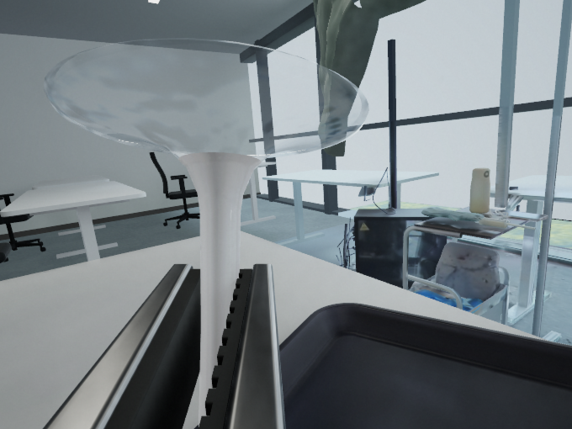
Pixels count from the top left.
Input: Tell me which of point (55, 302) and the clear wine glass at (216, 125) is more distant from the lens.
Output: point (55, 302)
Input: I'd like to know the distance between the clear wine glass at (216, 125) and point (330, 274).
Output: approx. 502 millimeters
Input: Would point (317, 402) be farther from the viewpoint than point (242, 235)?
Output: no
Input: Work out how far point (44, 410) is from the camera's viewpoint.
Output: approx. 291 millimeters
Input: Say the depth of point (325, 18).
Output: approx. 172 millimeters
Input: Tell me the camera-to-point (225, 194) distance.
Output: approx. 72 millimeters
